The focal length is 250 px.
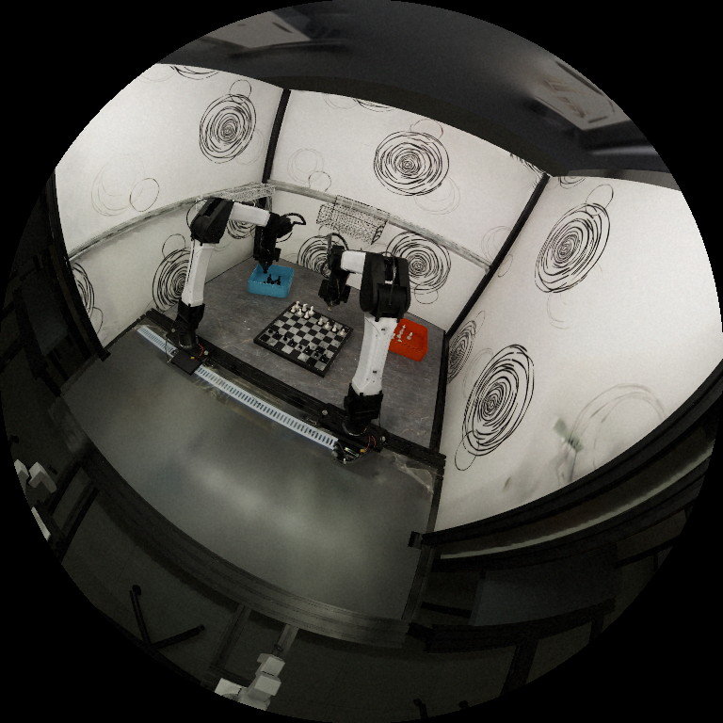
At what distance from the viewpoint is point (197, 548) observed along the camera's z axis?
1.184 ft

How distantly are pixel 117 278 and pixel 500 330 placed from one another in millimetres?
1324

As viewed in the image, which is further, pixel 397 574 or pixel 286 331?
pixel 286 331

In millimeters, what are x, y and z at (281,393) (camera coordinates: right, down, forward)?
(-240, 94, 716)

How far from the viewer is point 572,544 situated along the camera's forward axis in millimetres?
240

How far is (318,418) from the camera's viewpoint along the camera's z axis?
67.1cm

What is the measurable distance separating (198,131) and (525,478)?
1.369 metres

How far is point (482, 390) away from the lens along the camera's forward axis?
0.702m

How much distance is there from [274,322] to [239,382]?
29.1 cm

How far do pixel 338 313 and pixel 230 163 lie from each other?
861 mm

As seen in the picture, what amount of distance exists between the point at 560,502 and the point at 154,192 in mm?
1270

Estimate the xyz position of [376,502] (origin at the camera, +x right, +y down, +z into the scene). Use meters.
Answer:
(0.038, 0.365, 0.577)

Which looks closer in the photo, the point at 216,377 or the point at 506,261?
the point at 216,377

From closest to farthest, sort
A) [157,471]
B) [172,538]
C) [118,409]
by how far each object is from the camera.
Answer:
1. [172,538]
2. [157,471]
3. [118,409]

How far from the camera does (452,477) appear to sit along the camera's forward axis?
0.628 meters

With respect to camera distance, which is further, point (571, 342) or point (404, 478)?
point (404, 478)

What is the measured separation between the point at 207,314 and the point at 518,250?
1250 mm

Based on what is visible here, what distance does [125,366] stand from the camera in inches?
22.10

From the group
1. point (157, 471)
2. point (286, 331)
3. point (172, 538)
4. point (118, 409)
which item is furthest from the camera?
point (286, 331)

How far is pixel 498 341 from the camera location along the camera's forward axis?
28.58 inches

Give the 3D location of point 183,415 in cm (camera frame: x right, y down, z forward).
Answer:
(-49.2, 14.9, 55.6)

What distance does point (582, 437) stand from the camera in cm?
27.1

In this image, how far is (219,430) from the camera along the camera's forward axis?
0.573m
